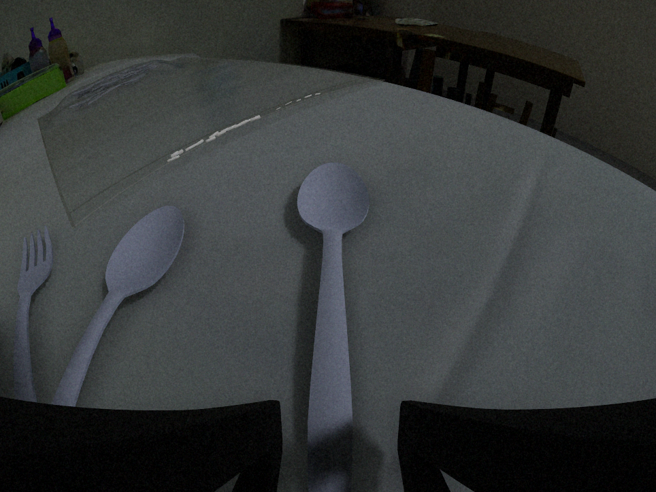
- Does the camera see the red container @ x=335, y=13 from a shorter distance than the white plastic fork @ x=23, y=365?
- No.
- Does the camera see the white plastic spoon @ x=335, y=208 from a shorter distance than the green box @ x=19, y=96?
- Yes.
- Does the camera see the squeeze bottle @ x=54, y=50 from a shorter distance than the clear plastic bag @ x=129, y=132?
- No.
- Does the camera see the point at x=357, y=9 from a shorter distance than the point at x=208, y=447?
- No.
